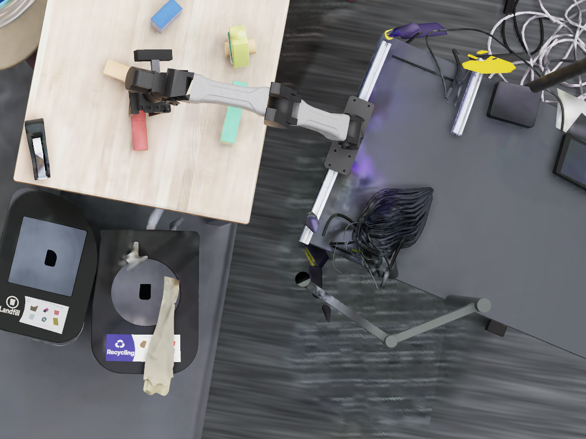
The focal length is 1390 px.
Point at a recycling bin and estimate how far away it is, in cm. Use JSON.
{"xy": [151, 270], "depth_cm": 414.0}
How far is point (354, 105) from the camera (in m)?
3.585
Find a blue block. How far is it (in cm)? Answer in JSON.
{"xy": [166, 12], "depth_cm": 341.3}
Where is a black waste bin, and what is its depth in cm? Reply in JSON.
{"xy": [24, 272], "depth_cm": 410.3}
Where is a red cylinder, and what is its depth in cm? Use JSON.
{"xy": [140, 138], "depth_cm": 343.8}
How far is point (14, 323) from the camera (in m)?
3.898
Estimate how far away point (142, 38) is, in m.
3.483
